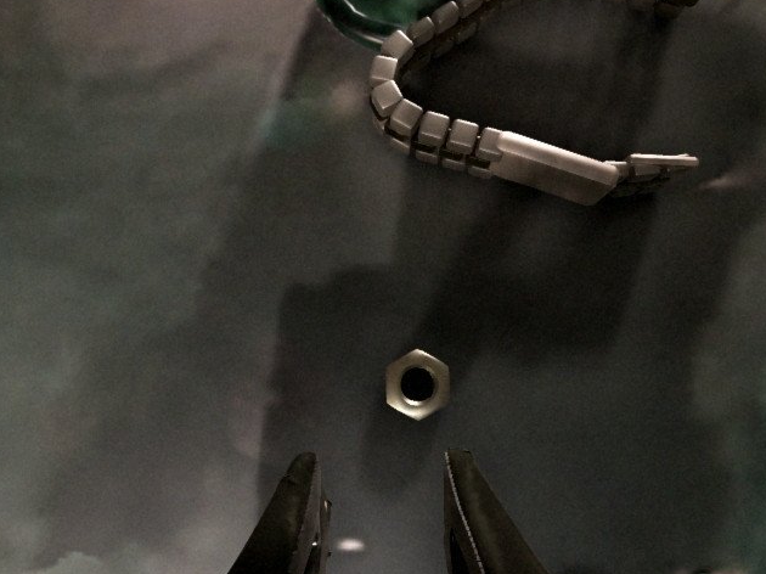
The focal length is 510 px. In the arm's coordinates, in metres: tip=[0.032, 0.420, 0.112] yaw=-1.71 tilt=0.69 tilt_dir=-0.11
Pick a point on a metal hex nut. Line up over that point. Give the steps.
Metal hex nut: at (399, 370)
Where the gripper would land: (384, 445)
Offset right in the image: about 0.004 m
Offset up in the image: about 0.020 m
Image right, in the arm's axes = (cos(yaw), sin(yaw)) = (cos(-1.71), sin(-1.71)) = (-0.139, -0.990)
Image up, in the arm's axes = (-sin(yaw), cos(yaw)) = (0.990, -0.139)
Move = offset right * image right + offset up * image up = 0.004 * (-0.139, -0.990) + 0.020 * (0.990, -0.139) = (0.019, -0.007) m
New position = tip + move = (0.032, 0.420) + (0.019, -0.007) = (0.051, 0.413) m
Length of the move = sqrt(0.019^2 + (-0.007)^2) = 0.02025 m
Lined up before the move (within 0.02 m)? 0.02025 >= 0.02, so no
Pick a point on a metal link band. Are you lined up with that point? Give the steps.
Metal link band: at (493, 159)
Where the gripper would land: (384, 445)
Offset right in the image: about 0.028 m
Offset up in the image: about 0.069 m
Image right, in the arm's axes = (cos(yaw), sin(yaw)) = (cos(-1.71), sin(-1.71)) = (-0.139, -0.990)
Image up, in the arm's axes = (-sin(yaw), cos(yaw)) = (0.990, -0.139)
Move = offset right * image right + offset up * image up = 0.028 * (-0.139, -0.990) + 0.069 * (0.990, -0.139) = (0.064, -0.037) m
New position = tip + move = (0.032, 0.420) + (0.064, -0.037) = (0.096, 0.383) m
Length of the move = sqrt(0.064^2 + (-0.037)^2) = 0.074 m
Lined up (within 0.02 m)? 0.074 >= 0.02, so no
